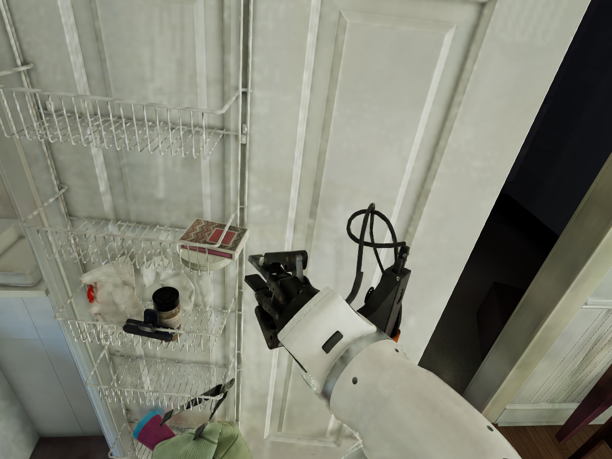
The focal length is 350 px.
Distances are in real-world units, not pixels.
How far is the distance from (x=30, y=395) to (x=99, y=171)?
142.3cm

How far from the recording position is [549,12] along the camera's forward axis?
1.437 feet

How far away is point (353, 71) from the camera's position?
0.48 m

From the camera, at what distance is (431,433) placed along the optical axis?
248 mm

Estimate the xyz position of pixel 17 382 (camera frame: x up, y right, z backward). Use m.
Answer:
(-0.609, -1.153, -1.388)

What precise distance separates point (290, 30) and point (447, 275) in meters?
0.50

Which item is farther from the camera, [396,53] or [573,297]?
[573,297]

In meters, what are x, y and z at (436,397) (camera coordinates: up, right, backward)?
(-0.124, 0.096, -0.267)

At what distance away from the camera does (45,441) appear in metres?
1.61

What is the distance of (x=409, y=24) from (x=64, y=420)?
6.517 feet

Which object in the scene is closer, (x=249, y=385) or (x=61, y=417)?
(x=249, y=385)

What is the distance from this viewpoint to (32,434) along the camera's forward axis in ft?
5.13

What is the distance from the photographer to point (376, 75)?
0.48 meters

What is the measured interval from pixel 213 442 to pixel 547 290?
1.43 metres

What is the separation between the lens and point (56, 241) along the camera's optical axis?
651mm

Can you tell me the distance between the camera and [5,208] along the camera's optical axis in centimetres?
97.2

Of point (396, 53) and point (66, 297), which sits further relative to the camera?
point (66, 297)
